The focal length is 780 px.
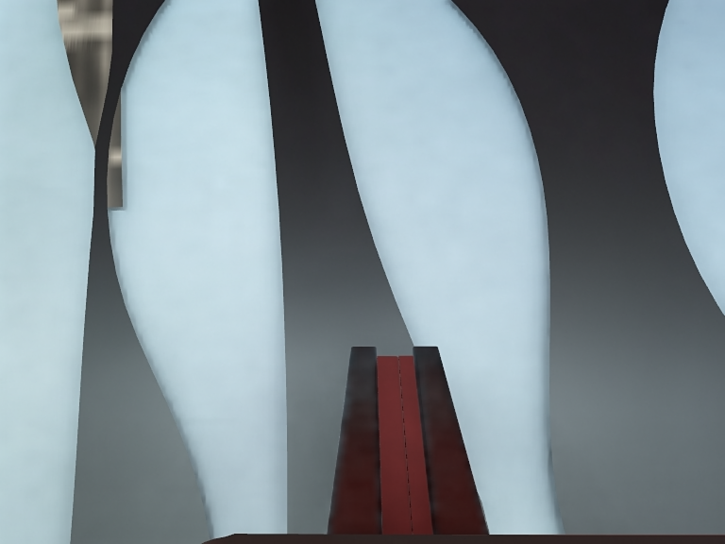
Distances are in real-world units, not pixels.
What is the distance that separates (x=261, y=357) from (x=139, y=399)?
0.084 feet

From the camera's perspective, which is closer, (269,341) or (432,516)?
(432,516)

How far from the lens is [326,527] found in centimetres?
15.0

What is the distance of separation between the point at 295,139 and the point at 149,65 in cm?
3.9

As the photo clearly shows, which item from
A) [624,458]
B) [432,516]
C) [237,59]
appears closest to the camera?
[432,516]

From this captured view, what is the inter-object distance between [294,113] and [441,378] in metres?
0.089

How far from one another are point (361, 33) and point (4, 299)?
97 millimetres

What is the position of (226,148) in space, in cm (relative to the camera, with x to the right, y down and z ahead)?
(-3.0, -2.7, 17.2)

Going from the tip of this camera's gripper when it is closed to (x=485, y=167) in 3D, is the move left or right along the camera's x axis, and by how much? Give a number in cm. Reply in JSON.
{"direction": "right", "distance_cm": 2.2}

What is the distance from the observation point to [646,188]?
167mm

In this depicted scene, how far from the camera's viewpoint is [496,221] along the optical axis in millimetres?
168

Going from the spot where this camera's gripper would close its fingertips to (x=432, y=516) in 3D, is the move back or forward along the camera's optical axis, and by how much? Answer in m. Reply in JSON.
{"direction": "back", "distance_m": 0.034}

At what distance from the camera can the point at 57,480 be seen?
15.5cm

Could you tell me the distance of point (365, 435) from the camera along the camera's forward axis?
0.090 meters

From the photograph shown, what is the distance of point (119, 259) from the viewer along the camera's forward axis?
0.545ft

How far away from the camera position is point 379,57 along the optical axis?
0.583 feet

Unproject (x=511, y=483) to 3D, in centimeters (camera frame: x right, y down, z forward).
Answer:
(2.9, 4.2, 15.5)

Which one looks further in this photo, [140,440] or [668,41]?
[668,41]

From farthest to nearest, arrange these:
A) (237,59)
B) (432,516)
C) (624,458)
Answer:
(237,59), (624,458), (432,516)

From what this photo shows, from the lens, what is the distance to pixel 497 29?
0.581 ft

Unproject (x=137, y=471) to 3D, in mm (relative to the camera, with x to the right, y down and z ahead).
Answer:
(-44, 39, 153)

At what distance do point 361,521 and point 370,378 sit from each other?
0.026 meters

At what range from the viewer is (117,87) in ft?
0.569

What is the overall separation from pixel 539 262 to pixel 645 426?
3.9cm

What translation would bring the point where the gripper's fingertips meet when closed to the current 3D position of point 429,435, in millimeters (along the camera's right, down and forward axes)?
(3, -2, -22)

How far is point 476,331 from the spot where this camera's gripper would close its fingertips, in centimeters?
5.4

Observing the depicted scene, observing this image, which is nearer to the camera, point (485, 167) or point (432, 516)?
point (432, 516)
